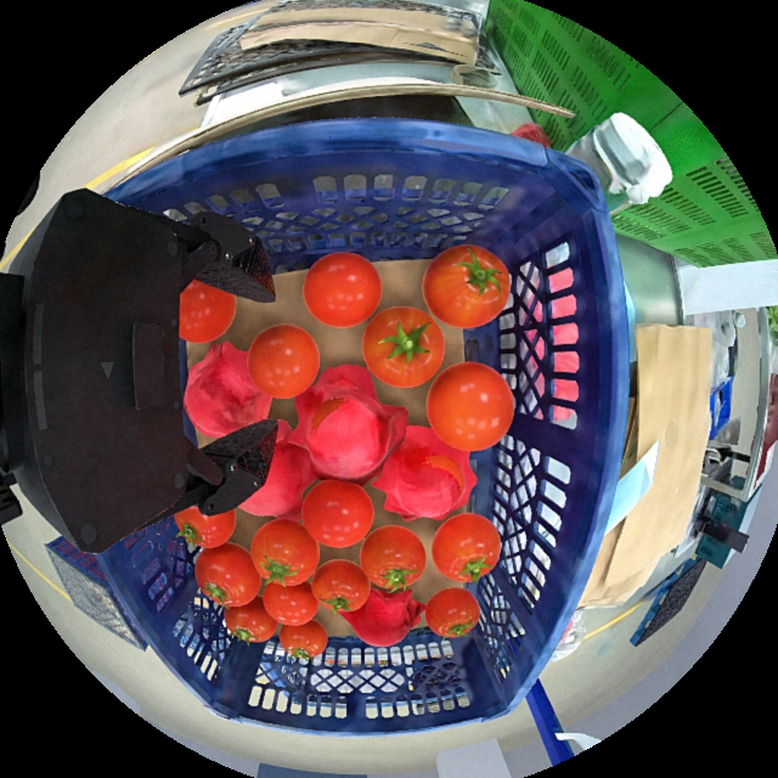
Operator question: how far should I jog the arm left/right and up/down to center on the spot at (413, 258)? 10.1 centimetres to the right and 9.5 centimetres up should do it.
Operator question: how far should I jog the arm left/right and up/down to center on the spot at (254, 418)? 3.5 centimetres to the left and 4.9 centimetres down should do it.
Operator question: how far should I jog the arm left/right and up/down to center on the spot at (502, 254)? 17.9 centimetres to the right and 9.5 centimetres up should do it.
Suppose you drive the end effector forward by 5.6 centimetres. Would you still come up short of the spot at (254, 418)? no
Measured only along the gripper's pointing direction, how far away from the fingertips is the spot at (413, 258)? About 6.6 centimetres along the axis.
